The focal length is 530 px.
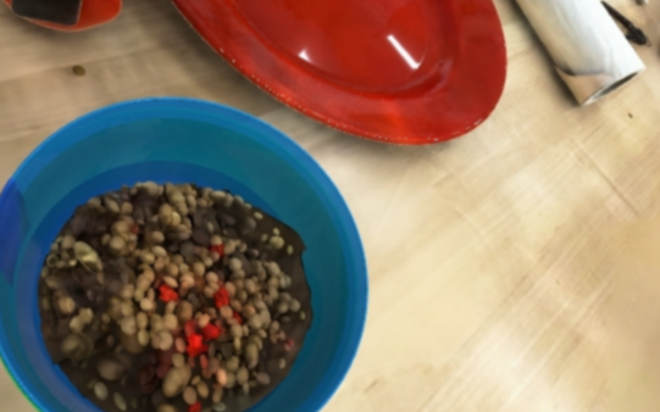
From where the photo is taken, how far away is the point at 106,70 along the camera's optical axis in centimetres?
24.3

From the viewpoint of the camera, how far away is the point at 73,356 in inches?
6.65

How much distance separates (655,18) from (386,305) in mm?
595

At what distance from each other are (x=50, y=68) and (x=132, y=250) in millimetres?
102

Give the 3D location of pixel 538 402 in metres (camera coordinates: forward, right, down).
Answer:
(0.286, 0.113, 0.106)

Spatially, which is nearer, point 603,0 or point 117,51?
point 117,51

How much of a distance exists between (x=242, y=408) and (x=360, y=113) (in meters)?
0.16

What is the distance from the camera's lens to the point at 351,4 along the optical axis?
340mm

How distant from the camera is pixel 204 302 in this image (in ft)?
0.62

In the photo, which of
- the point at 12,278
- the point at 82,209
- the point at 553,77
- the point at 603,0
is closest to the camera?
the point at 12,278

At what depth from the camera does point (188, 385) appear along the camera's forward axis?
0.18m

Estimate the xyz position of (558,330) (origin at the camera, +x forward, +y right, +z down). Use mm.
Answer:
(317, 137, 75)

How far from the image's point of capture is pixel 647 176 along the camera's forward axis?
1.485 feet

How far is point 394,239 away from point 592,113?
0.27 m

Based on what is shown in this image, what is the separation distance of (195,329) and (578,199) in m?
0.31

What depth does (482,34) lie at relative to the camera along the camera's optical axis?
0.37m

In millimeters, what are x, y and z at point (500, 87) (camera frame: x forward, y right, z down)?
(346, 114, -79)

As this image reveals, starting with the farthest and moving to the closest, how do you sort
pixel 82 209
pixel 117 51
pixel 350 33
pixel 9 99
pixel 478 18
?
pixel 478 18 > pixel 350 33 > pixel 117 51 > pixel 9 99 > pixel 82 209

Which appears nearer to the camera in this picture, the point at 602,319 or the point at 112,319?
the point at 112,319

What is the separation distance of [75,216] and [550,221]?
0.29m

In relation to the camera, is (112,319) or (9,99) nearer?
(112,319)

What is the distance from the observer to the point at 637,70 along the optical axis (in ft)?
1.33

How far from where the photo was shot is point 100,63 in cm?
24.3
